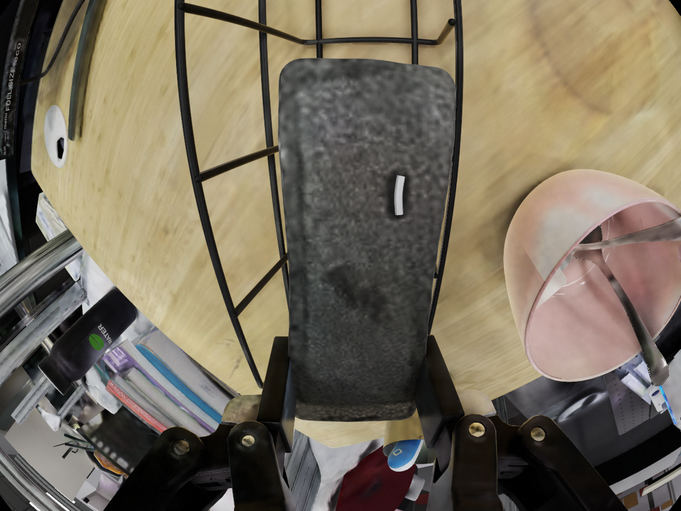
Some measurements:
depth of the utensil at (645, 341) relative to the black wire rack at (184, 110), how much more
(in cm) -> 2.2 cm
Give me the range from the camera to the dark grey eraser at (383, 221). (in cm) -> 7.6 cm
Verify: the black bottle at (102, 315) has smaller depth from the camera than the thick book at (181, 419). -> Yes
